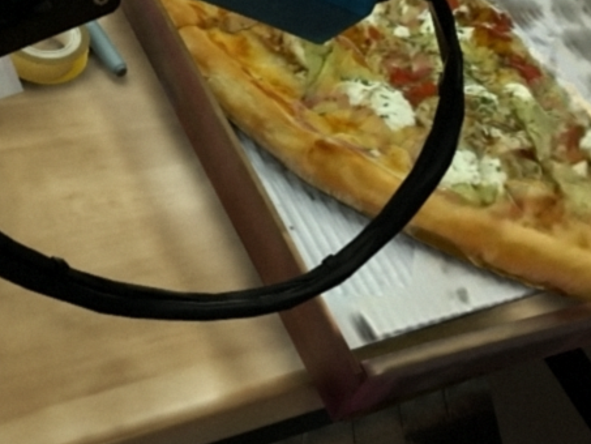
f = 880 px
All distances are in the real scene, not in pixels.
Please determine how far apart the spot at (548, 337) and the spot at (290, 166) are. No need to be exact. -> 0.14 meters or so.
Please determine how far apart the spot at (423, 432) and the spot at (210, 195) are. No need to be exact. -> 0.37 meters or so.
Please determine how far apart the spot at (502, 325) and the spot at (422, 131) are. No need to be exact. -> 0.13 meters or so.
